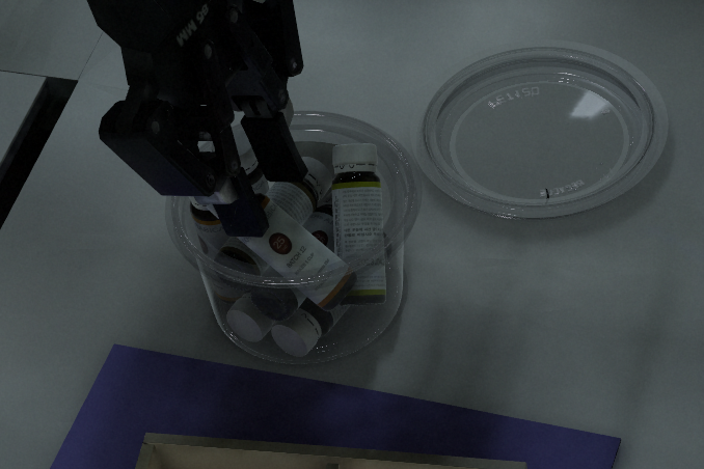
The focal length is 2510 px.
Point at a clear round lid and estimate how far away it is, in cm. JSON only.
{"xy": [521, 143], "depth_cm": 131.6}
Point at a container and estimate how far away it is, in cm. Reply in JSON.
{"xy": [312, 301], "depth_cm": 118.9}
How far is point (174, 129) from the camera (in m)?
1.10
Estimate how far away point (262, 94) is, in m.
1.17
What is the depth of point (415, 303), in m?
1.25
